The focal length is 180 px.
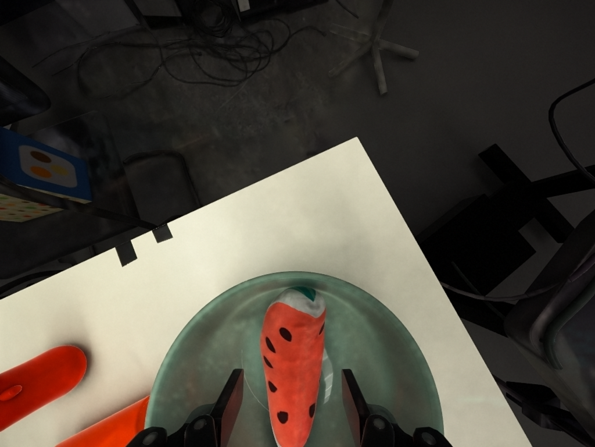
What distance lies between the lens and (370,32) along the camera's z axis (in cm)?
114.5

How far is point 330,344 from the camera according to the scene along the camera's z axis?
17.5cm

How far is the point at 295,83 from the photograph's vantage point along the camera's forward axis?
109.3cm

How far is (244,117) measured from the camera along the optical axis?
3.480 feet

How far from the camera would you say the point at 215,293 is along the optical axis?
0.194 meters

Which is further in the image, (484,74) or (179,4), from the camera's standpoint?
(484,74)

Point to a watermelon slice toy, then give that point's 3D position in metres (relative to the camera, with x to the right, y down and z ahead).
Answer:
(287, 366), at (-0.007, 0.101, 0.127)

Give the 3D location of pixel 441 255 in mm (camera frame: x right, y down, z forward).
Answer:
(607, 134, 760)

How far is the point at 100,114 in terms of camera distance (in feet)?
2.140

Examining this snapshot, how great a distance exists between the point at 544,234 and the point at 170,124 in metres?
2.185

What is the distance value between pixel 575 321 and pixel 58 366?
1.670 feet

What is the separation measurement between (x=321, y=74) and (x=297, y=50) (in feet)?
0.717

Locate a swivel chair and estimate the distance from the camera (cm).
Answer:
(371,41), 102.7 cm

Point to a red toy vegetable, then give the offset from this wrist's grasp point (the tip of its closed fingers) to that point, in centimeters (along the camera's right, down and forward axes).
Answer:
[28,386], offset (-21.3, 2.0, 1.3)

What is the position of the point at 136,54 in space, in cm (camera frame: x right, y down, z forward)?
(-99.0, -104.0, 111.1)

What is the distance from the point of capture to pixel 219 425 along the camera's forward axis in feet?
0.292

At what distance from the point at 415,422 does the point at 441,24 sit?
1945mm

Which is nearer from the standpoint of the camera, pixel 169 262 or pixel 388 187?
pixel 169 262

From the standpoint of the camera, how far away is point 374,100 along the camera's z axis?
1082mm

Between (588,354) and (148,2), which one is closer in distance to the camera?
(588,354)
